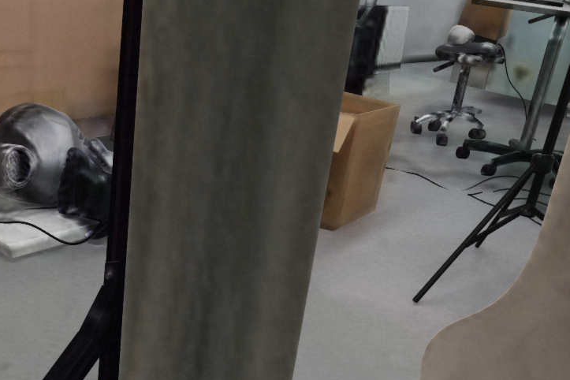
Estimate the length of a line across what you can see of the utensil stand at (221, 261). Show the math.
Actual span ≈ 1.8 cm
Opposite edges: (126, 255), (312, 267)
Span in the image = √((312 − 126)² + (267 − 255)²) = 186 px
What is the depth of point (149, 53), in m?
0.066
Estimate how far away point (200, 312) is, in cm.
7.1
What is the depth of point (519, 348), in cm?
11.9
